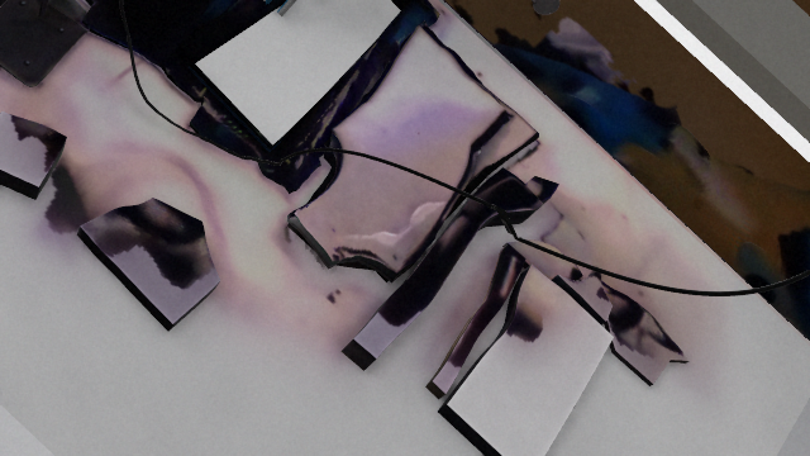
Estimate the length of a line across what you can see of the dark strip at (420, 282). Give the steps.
True span ≈ 7.3 cm
Edge pixels: (410, 272), (435, 296)
Span in pixels = sqrt((435 - 410)^2 + (296 - 272)^2) = 35 px
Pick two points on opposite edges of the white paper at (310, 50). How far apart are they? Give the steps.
True span ≈ 21.4 cm
Edge pixels: (272, 12), (339, 79)
Span in pixels = sqrt((339 - 272)^2 + (79 - 12)^2) = 95 px
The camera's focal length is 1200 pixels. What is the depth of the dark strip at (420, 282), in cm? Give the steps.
Depth = focal length * true span / span in pixels = 1200 * 7.3 / 35 = 250.3 cm
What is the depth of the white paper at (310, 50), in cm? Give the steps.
Depth = focal length * true span / span in pixels = 1200 * 21.4 / 95 = 270.3 cm
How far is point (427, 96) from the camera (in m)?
2.759
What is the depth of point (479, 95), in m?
2.833
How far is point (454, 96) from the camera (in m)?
2.797
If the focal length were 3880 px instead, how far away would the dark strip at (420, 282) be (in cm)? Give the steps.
Depth = focal length * true span / span in pixels = 3880 * 7.3 / 35 = 809.3 cm
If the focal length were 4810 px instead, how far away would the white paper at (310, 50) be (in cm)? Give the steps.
Depth = focal length * true span / span in pixels = 4810 * 21.4 / 95 = 1083.5 cm
